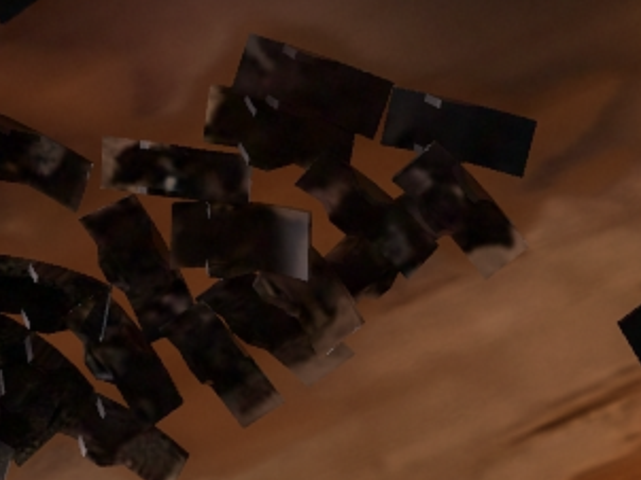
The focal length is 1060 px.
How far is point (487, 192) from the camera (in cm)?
21.9
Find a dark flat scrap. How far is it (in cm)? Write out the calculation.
Location: (115, 434)
Opposite edges: (57, 407), (180, 473)
Span in the image = √((180 - 57)² + (473 - 407)²) = 140 px
Real span ≈ 3.0 cm
Distance = focal length × real span / span in the image = 1060 × 3.0 / 140 = 22.7 cm
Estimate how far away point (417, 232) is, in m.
0.216
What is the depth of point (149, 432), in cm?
23.4
